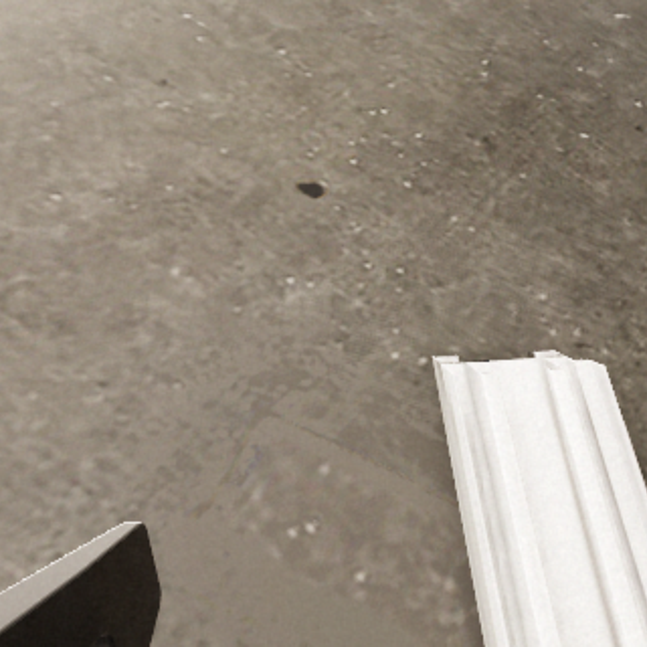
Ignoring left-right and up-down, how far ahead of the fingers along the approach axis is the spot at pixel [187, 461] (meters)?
About 0.212 metres.

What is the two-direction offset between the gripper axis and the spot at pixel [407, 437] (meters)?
Move 0.027 metres left and 0.142 metres down.

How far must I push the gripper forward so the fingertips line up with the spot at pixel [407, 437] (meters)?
0.238 metres along the approach axis.

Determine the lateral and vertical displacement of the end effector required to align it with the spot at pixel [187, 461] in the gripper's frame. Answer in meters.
Shift 0.124 metres left and 0.139 metres down.

